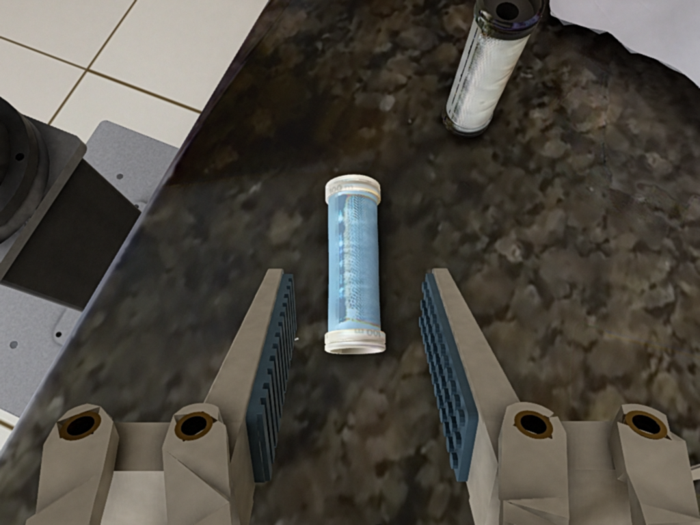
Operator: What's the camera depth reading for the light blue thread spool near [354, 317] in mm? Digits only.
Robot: 150
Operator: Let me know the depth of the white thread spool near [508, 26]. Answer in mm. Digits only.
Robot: 135
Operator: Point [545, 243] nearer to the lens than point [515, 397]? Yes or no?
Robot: no
